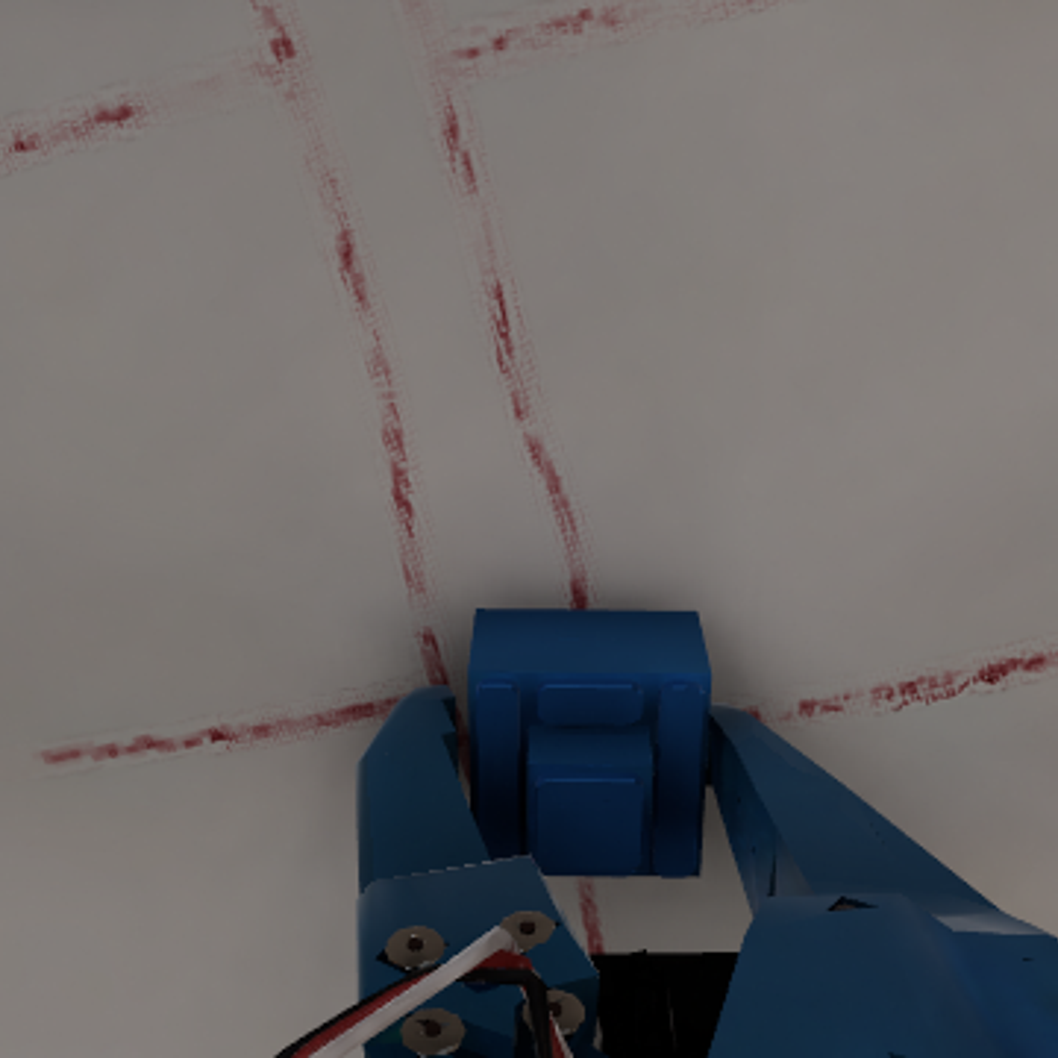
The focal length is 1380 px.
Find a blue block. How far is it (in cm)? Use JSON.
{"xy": [571, 692], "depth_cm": 17.9}
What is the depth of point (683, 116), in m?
0.173
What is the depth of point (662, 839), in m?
0.187
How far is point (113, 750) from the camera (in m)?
0.209
